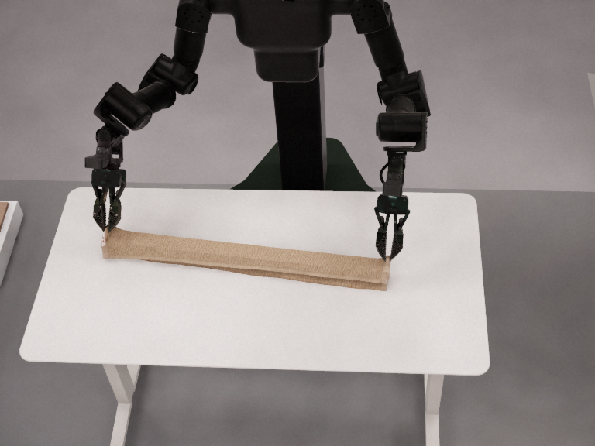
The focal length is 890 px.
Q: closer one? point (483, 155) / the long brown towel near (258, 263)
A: long brown towel near (258, 263)
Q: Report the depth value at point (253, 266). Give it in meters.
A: 2.40
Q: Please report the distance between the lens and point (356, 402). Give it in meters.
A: 3.03
